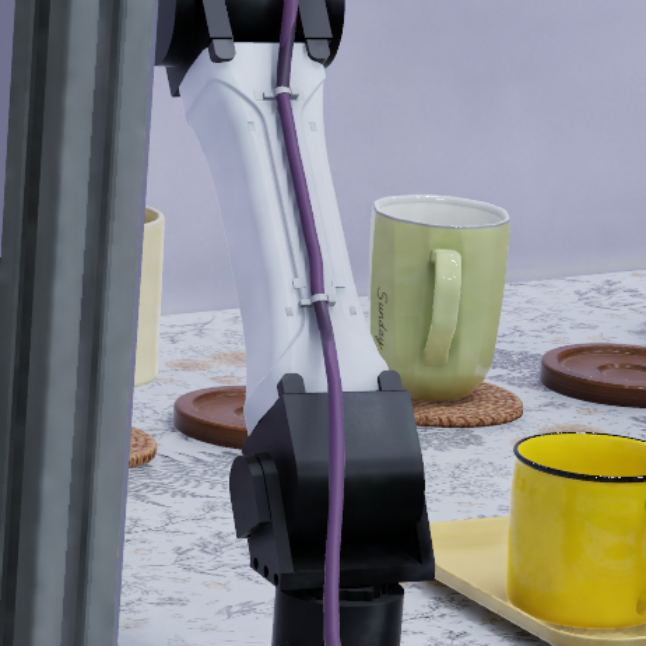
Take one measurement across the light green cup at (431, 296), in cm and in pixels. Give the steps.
Actual span ≈ 8.1 cm
Edge pixels: (367, 293), (501, 301)
Apparent span = √((501 − 367)² + (301 − 293)²) = 134 px
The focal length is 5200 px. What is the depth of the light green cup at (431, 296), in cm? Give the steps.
Depth = focal length × actual span ÷ apparent span = 5200 × 8.1 ÷ 134 = 314.3 cm
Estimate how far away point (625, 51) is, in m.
3.585
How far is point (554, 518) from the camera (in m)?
2.706
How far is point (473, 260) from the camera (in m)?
3.123
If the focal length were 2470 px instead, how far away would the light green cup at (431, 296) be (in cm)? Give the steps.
Depth = focal length × actual span ÷ apparent span = 2470 × 8.1 ÷ 134 = 149.3 cm
